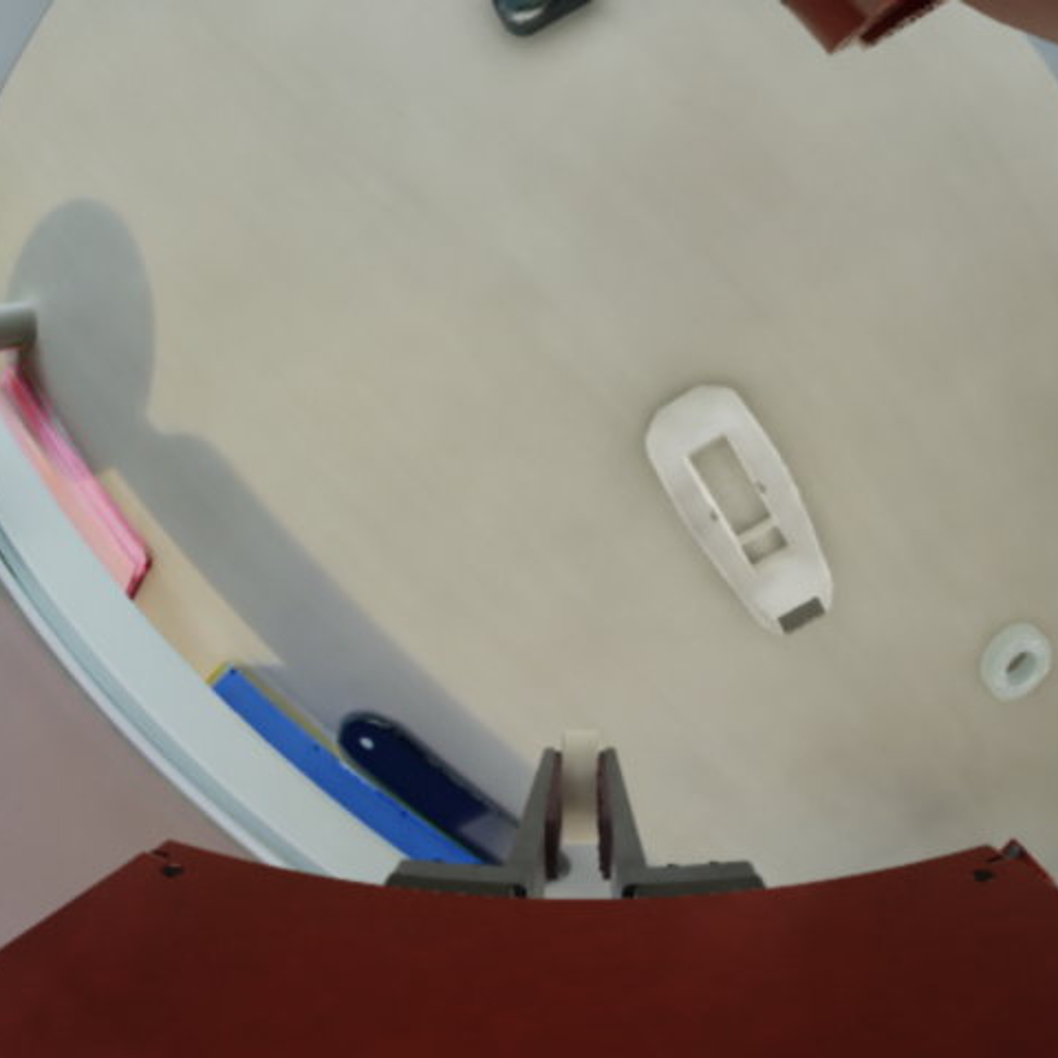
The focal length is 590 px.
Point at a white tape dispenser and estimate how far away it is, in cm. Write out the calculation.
Pixel: (724, 505)
Opposite edges: (678, 399), (811, 621)
Span in pixels = sqrt((811 - 678)^2 + (621 - 399)^2) = 259 px
Physical span ≈ 11.6 cm
Distance from the camera = focal length * physical span / span in pixels = 590 * 11.6 / 259 = 26.4 cm
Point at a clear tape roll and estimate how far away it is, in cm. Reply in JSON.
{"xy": [1017, 679], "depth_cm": 30.2}
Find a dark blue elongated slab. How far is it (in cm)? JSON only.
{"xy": [380, 743], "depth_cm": 37.0}
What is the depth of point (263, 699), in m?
0.361
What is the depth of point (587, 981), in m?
0.062
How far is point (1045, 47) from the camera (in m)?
0.404
